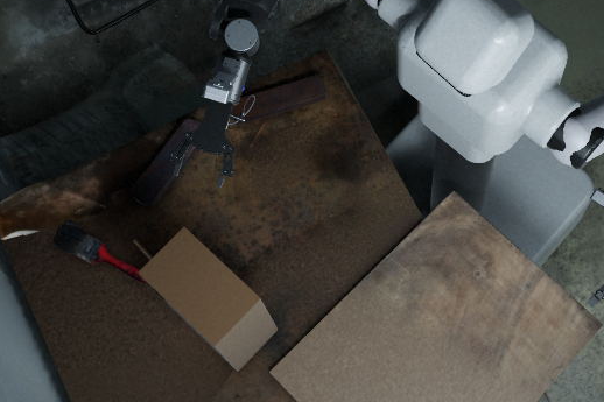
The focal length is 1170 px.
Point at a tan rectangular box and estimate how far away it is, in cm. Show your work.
Position in the image: (188, 266)
Edge pixels: (187, 322), (235, 273)
Size in the image = √((235 - 187)² + (322 - 273)²) = 69 px
True size ≈ 11.7 cm
Depth = focal length × true size / size in the image = 1170 × 11.7 / 69 = 198.4 cm
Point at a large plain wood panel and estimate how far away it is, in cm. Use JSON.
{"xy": [444, 346], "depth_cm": 233.1}
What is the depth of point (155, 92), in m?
3.149
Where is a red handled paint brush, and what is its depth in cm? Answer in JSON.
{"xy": [72, 232], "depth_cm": 241.4}
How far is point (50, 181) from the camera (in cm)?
246.7
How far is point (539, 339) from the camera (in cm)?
233.6
